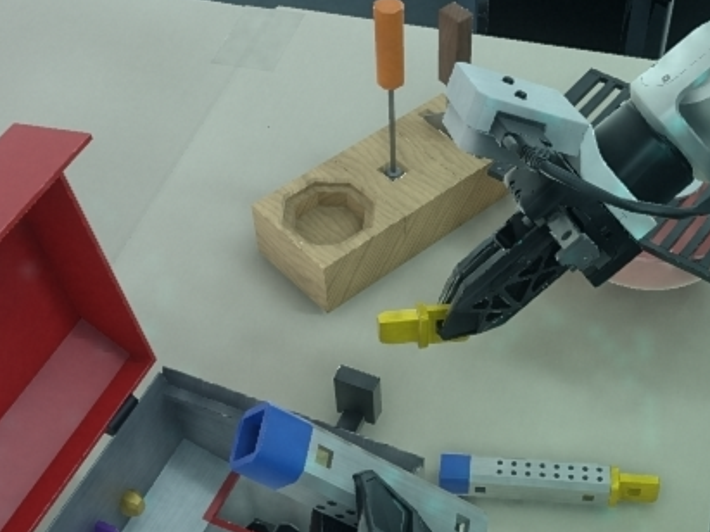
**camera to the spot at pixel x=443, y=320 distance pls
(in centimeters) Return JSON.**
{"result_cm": 56.1}

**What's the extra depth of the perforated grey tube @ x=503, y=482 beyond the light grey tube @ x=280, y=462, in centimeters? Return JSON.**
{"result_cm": 26.6}

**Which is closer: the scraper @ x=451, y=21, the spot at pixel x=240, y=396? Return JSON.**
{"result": "spot at pixel x=240, y=396"}

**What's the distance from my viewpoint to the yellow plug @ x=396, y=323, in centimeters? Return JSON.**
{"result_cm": 54.8}

